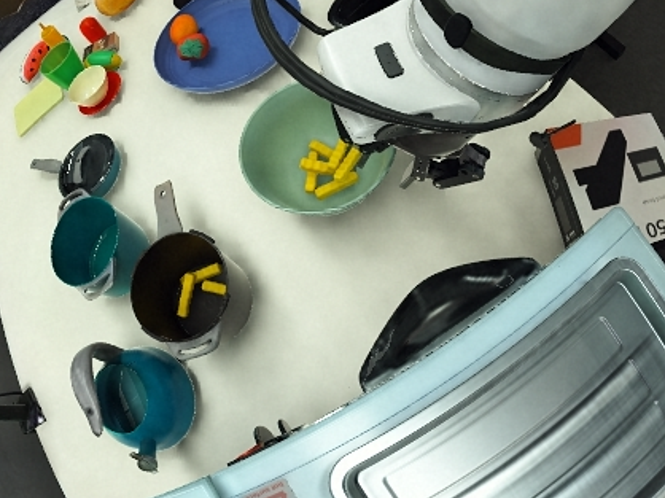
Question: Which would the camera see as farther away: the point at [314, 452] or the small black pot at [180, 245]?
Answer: small black pot at [180, 245]

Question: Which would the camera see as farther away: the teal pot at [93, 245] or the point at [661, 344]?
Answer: teal pot at [93, 245]

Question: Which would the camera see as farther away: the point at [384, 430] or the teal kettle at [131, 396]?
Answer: teal kettle at [131, 396]

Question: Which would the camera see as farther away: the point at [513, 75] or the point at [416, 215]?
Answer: point at [416, 215]

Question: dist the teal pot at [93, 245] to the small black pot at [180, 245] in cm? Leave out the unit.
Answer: 18.6

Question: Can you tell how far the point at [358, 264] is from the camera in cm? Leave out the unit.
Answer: 45.3

